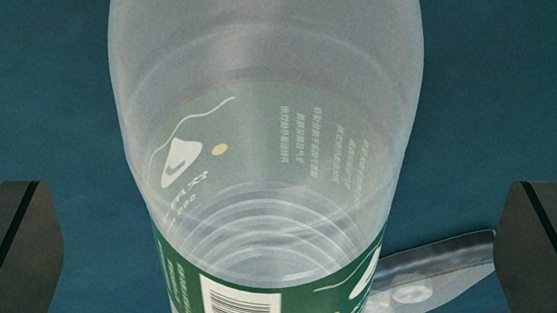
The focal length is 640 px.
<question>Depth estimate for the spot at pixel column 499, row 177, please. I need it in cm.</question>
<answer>Around 22.3 cm</answer>
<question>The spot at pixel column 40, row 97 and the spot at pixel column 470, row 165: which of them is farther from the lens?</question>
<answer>The spot at pixel column 470, row 165</answer>
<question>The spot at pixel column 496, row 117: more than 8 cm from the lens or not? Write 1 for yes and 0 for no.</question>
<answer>1</answer>
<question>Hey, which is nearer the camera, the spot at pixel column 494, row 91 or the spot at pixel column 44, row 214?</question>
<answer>The spot at pixel column 44, row 214</answer>
